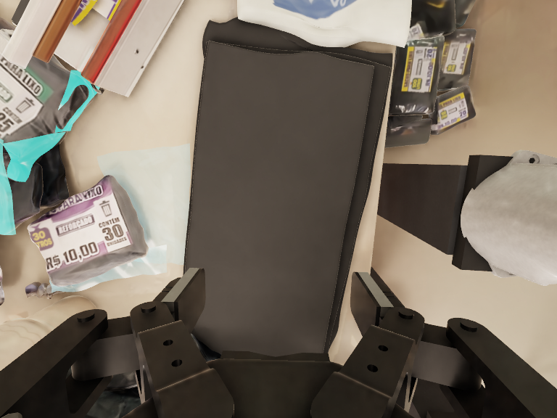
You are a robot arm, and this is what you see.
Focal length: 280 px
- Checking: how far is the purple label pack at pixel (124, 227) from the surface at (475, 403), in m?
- 0.432m
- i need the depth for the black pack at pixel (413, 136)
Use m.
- 1.100m
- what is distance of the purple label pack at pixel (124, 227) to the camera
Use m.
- 0.411m
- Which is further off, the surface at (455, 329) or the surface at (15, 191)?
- the surface at (15, 191)
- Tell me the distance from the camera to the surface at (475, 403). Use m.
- 0.088m
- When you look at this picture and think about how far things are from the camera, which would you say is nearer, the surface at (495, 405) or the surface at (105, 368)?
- the surface at (495, 405)
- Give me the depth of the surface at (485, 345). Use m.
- 0.084m
